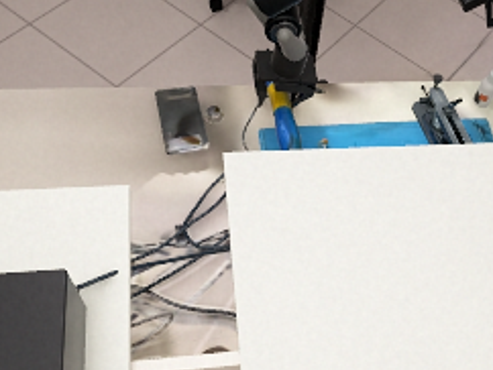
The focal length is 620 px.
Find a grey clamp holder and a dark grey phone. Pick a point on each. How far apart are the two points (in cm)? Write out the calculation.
Grey clamp holder: pixel (436, 102), depth ~ 115.8 cm
Dark grey phone: pixel (192, 137), depth ~ 108.8 cm
Gap in the image plane ~ 44.9 cm
Depth gap = 115.8 - 108.8 = 7.0 cm
Total distance = sqrt(gap in the image plane**2 + depth gap**2) = sqrt(44.9**2 + 7.0**2) = 45.4 cm
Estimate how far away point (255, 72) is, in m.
1.05
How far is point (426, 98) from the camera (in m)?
1.20
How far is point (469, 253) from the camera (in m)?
0.80
